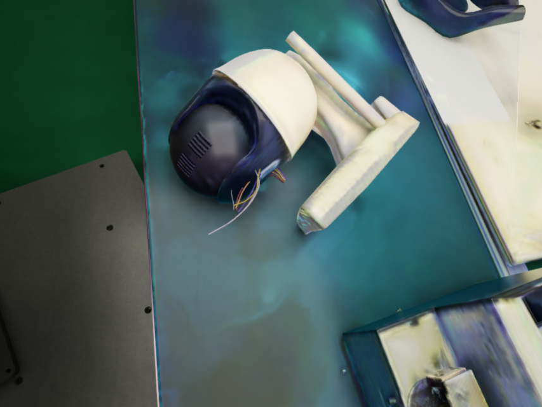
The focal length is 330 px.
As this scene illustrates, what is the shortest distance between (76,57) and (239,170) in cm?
138.9

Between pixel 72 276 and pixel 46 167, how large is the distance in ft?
2.251

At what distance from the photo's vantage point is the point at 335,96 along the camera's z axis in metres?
0.332

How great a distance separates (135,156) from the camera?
3.959 ft

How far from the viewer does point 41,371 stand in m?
0.568

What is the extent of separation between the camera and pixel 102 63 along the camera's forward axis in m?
1.347

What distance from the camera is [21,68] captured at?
1276 mm

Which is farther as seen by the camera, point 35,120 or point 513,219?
point 35,120

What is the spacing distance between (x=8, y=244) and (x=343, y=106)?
673mm

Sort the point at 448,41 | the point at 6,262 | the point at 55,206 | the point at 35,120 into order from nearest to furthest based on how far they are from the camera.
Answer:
1. the point at 448,41
2. the point at 6,262
3. the point at 55,206
4. the point at 35,120

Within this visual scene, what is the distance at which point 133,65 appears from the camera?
136.7cm

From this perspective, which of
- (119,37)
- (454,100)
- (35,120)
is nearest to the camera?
(454,100)

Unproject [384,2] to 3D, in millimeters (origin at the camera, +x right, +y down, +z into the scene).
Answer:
(202, -354, 568)

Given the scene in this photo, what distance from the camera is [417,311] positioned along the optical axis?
304 mm

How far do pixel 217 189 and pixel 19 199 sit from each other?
57.3 centimetres

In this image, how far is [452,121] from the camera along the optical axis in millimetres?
477

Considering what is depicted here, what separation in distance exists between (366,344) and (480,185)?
29.2cm

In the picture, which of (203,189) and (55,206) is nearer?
(203,189)

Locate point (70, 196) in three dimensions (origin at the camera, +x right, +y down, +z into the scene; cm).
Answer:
(-41.6, -1.5, 69.4)

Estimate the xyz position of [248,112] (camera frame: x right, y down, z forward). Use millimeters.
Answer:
(-20, -83, 298)

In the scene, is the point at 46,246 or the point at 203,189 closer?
the point at 203,189

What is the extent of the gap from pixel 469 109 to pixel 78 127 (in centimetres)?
124.7

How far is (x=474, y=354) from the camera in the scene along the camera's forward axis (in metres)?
0.250
